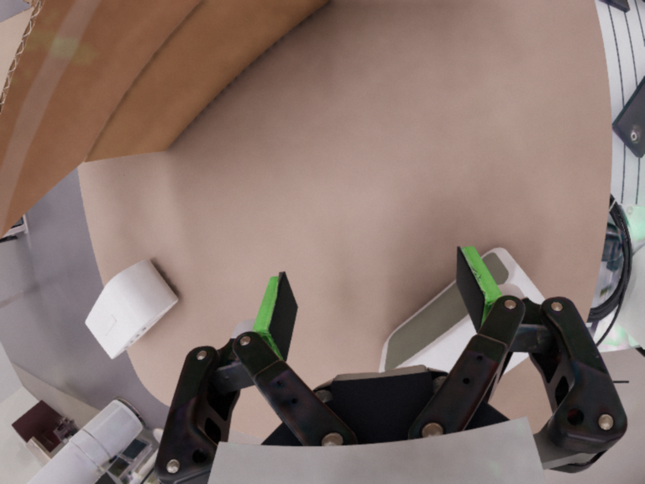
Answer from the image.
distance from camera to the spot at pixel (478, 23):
187 millimeters
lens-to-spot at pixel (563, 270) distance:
225 millimeters
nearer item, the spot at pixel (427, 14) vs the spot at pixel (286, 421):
The spot at pixel (286, 421)
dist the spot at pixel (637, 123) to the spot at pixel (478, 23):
289 millimeters
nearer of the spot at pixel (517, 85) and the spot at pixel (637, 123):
The spot at pixel (517, 85)
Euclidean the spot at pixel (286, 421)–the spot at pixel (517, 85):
263 millimeters
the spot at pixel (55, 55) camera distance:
65 millimeters
